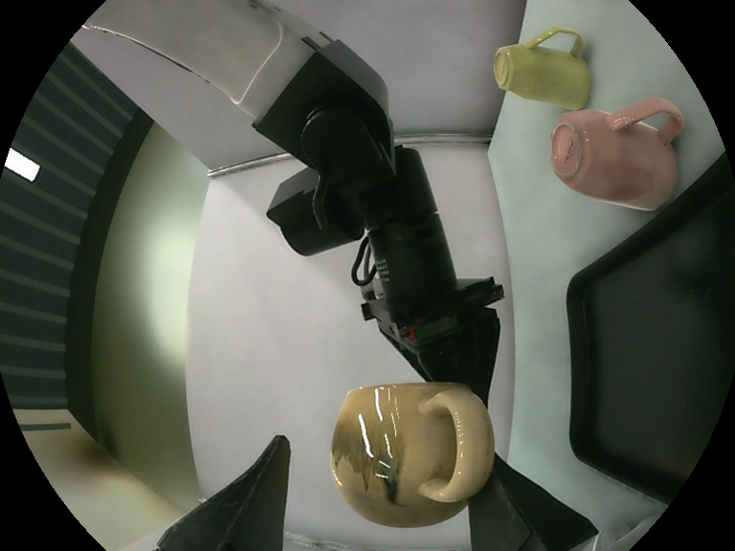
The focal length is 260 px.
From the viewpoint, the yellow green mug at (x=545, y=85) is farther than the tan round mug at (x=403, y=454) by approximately 3.5 in.
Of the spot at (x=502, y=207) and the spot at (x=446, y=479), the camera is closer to the spot at (x=446, y=479).
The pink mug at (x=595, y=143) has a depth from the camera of 4.6 in.
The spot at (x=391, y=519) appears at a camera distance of 3.7 in.
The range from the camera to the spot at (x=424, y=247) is 6.6 in.
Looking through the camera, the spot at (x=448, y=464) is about 3.9 in away.
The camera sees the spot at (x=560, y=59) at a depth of 6.6 in.
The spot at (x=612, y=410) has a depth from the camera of 6.8 in.
